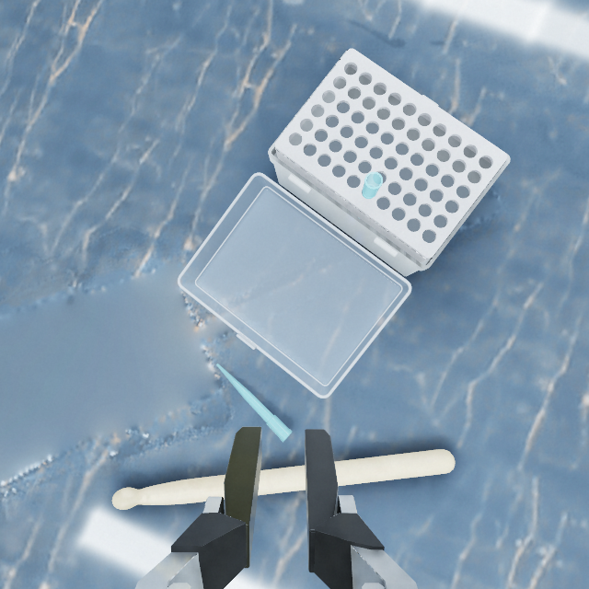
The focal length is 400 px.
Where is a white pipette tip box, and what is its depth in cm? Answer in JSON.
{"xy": [356, 125], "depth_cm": 23.0}
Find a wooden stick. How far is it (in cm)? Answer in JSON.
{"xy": [390, 464], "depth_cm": 25.6}
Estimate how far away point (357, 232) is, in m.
0.260
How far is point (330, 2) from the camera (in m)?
0.298
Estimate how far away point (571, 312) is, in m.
0.271
